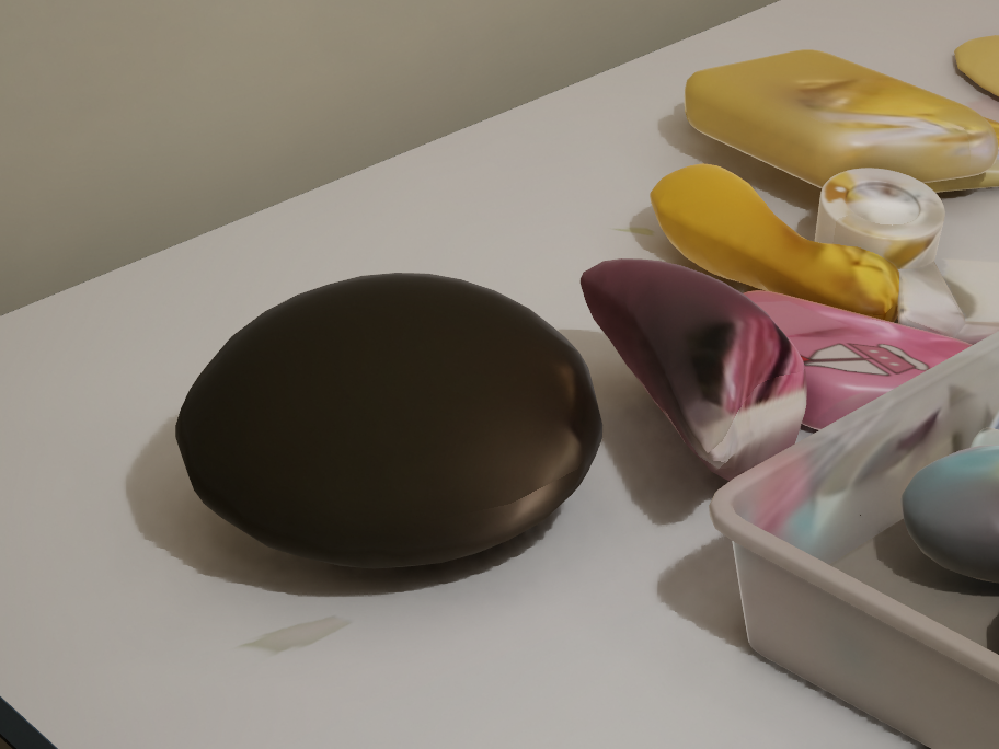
Q1. How wide does the dark brown ovoid at (421,465) measure? In meters, please. Round it.
A1. 0.2

